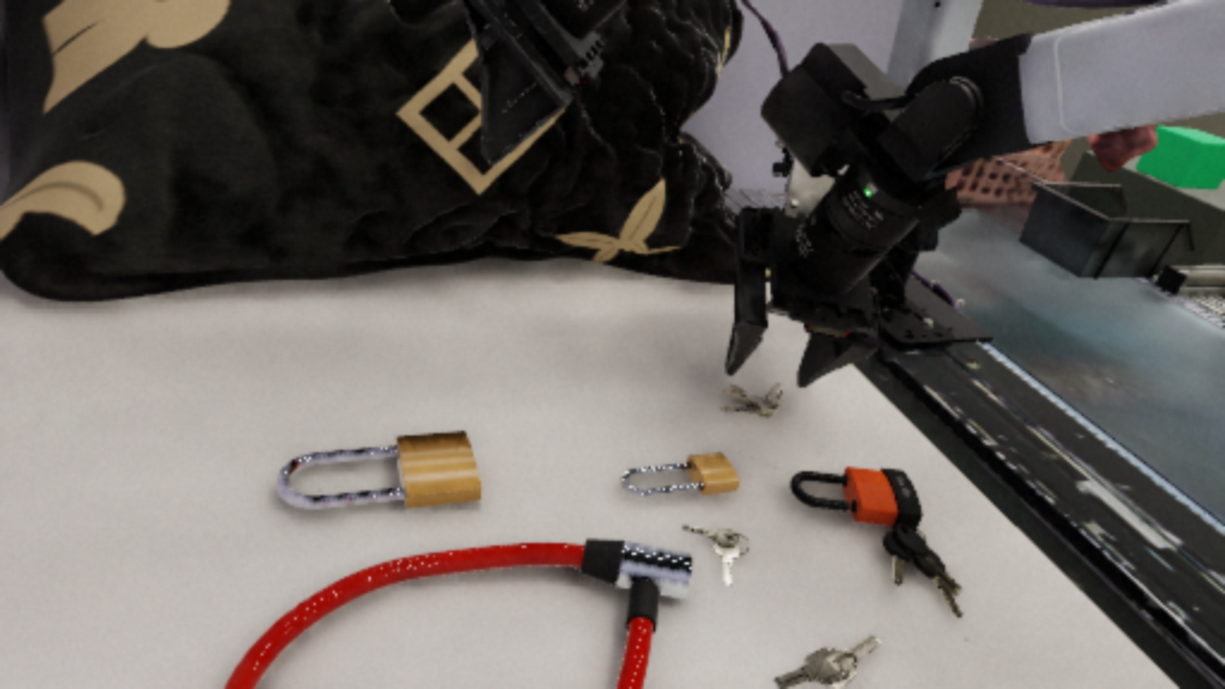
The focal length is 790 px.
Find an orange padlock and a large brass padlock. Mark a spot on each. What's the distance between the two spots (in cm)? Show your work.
Orange padlock: at (881, 494), depth ~ 52.6 cm
Large brass padlock: at (427, 455), depth ~ 49.1 cm
Offset across the image ~ 29.8 cm
Depth offset = 52.6 - 49.1 = 3.5 cm
Total distance = sqrt(offset across the image**2 + depth offset**2) = sqrt(29.8**2 + 3.5**2) = 30.0 cm
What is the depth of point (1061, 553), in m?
0.551
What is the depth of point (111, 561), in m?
0.409
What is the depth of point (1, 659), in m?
0.355
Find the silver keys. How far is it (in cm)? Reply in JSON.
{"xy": [843, 666], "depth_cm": 42.2}
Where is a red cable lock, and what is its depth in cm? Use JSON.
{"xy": [656, 572], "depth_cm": 43.3}
